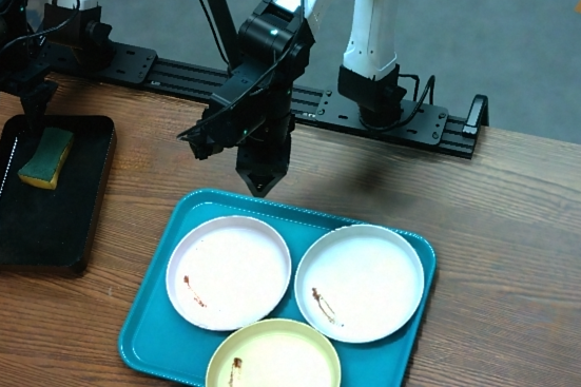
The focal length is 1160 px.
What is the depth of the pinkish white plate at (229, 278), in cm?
169.8
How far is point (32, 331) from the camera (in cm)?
170.6
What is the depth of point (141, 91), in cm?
192.3
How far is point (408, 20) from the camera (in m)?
2.862
